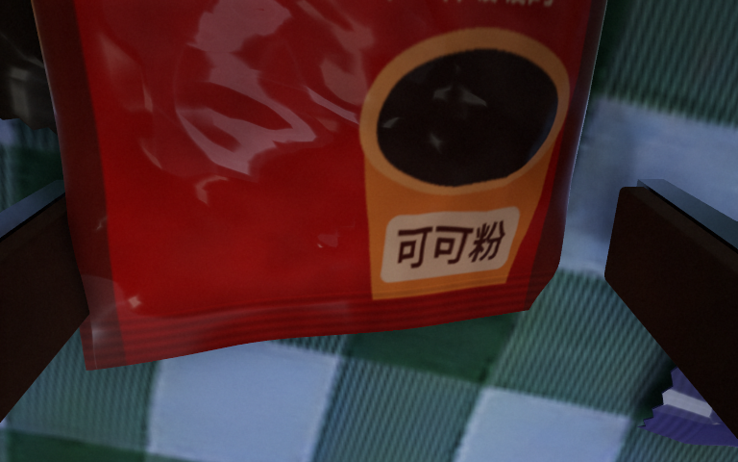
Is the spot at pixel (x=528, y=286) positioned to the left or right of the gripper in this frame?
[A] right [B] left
[A] right

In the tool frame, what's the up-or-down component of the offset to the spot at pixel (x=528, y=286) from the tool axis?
Down 13 mm.

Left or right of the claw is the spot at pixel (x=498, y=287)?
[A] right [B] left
[A] right

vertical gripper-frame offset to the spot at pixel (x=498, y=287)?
Down 12 mm.

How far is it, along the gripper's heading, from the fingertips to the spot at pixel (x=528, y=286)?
7 mm.

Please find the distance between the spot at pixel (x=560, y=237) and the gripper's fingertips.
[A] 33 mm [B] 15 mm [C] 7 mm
[A] 33 mm

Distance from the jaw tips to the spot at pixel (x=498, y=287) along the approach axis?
6 mm.

